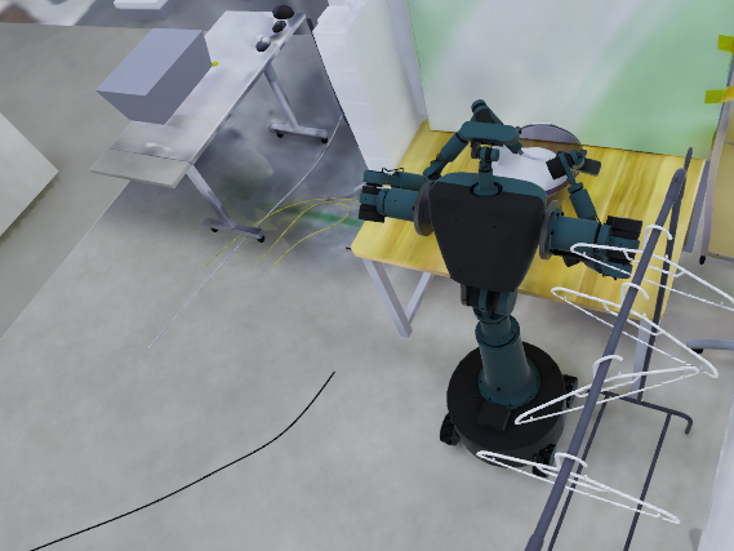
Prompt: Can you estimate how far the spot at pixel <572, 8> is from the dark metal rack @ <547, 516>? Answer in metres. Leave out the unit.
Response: 1.75

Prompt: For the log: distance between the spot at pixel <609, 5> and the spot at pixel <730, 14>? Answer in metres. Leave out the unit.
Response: 0.37

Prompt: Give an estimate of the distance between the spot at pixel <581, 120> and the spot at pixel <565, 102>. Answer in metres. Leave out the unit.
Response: 0.10

